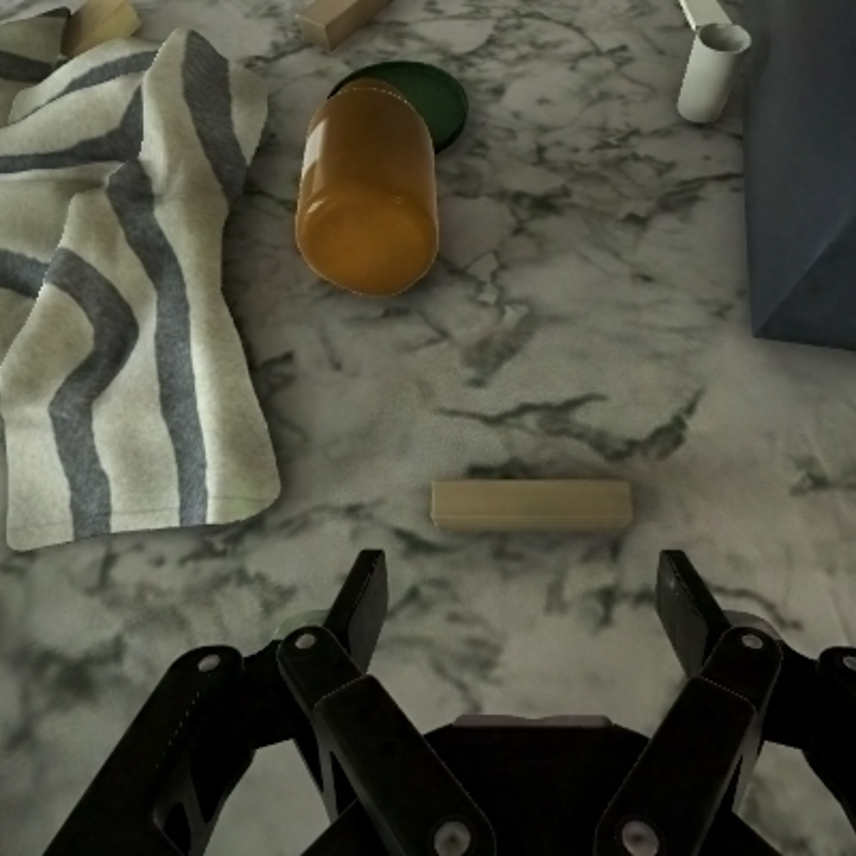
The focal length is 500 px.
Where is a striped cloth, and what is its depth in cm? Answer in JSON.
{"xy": [110, 236], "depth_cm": 23.0}
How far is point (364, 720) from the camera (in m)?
0.087
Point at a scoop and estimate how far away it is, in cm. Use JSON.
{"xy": [715, 33], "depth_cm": 28.4}
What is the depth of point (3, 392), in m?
0.219
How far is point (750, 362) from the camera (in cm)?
24.1
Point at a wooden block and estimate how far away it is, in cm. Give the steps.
Location: (544, 510)
Edge pixels: (432, 506), (633, 506)
Size in the image = 633 - 432 = 201 px
Real size ≈ 7.5 cm
Depth = focal length * real size / size in the image = 500 * 7.5 / 201 = 18.7 cm
